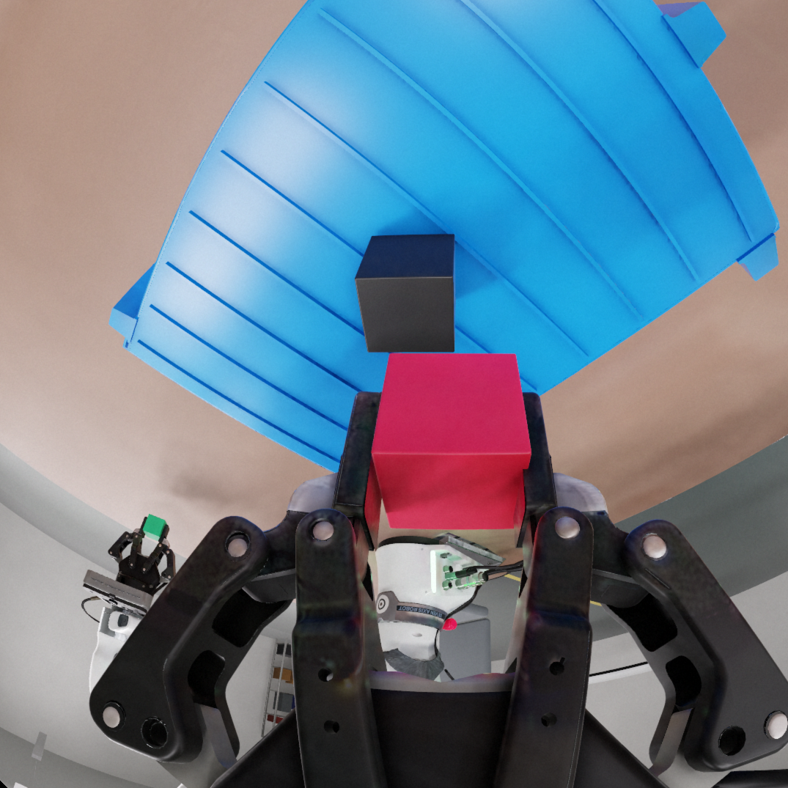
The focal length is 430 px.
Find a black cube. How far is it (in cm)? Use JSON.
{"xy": [395, 302], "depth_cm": 15.4}
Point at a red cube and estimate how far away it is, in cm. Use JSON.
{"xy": [448, 458], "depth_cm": 9.2}
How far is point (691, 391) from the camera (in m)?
0.459
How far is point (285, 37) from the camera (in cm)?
11.8
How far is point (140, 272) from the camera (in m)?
0.352
